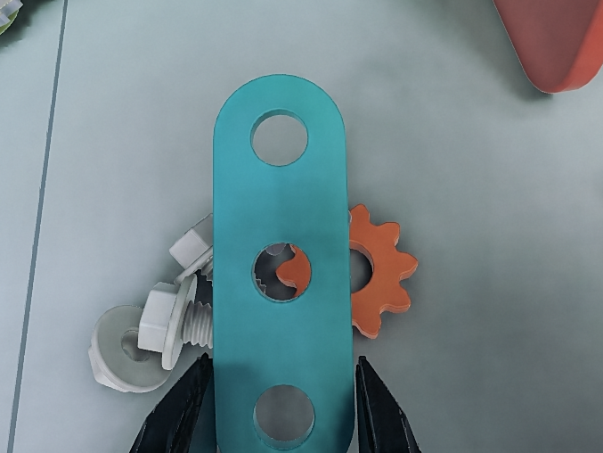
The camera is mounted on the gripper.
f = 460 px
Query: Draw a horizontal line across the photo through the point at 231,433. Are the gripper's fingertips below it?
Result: No.
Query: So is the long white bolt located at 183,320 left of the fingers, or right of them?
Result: Left.
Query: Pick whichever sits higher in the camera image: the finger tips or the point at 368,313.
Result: The point at 368,313.
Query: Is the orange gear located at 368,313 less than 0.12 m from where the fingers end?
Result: Yes.
